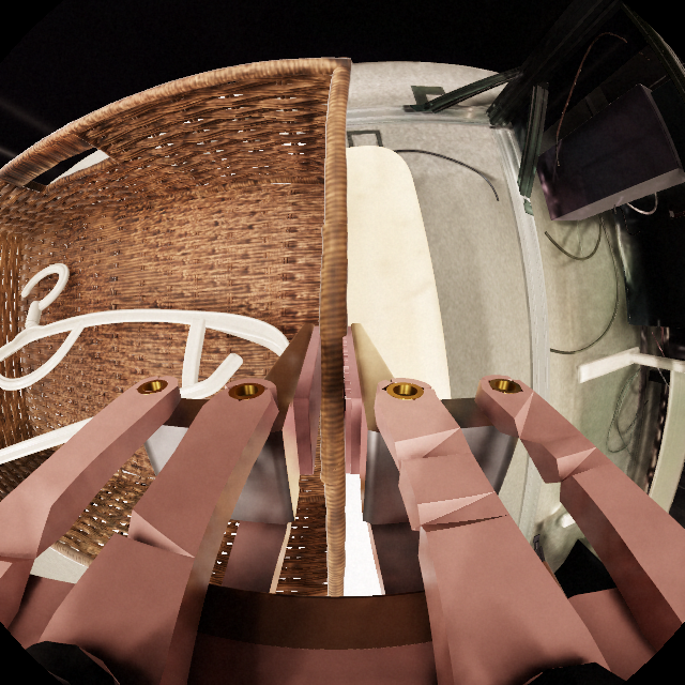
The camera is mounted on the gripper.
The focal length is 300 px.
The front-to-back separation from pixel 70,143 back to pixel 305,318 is 11.6 cm.
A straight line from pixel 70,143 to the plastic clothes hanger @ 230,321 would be 15.9 cm long.
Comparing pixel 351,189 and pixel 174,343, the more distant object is pixel 351,189.
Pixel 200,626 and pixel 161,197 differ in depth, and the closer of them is pixel 200,626.
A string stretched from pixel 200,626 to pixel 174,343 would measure 22.8 cm.
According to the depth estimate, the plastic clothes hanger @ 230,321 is 18.9 cm from the camera.
